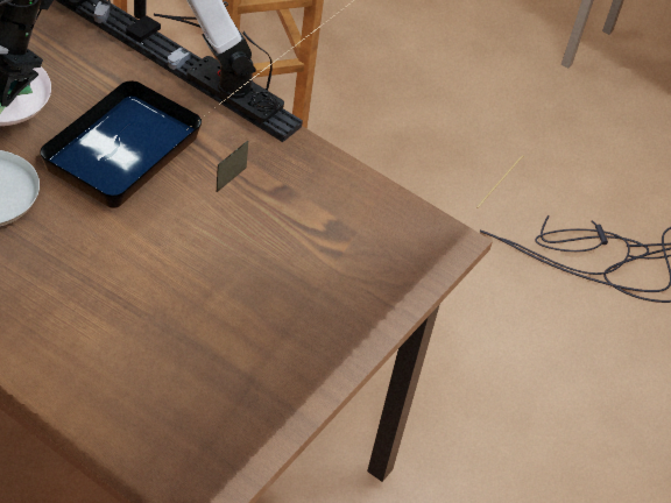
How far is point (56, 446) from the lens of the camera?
186.8cm

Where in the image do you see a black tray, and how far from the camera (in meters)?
[133, 119], 2.332 meters

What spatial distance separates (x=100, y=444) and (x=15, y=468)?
89.9cm

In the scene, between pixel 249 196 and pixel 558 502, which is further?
pixel 558 502

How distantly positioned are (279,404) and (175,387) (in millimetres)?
168

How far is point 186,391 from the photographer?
195.3 cm

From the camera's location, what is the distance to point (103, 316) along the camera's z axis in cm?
203.2

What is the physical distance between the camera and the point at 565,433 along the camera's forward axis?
114.50 inches

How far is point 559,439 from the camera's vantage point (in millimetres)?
2895

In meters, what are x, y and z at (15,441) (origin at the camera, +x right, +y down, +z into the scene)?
(-0.712, 0.424, 2.728)

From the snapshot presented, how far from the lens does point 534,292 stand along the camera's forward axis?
3.188 m

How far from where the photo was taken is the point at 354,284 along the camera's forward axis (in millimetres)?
2138

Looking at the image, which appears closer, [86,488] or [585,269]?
[86,488]

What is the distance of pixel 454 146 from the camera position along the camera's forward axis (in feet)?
11.549

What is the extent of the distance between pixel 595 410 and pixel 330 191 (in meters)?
1.061

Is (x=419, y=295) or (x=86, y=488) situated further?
(x=86, y=488)

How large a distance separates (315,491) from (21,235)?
0.966m

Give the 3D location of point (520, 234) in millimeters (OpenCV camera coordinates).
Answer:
(502, -46, 3319)
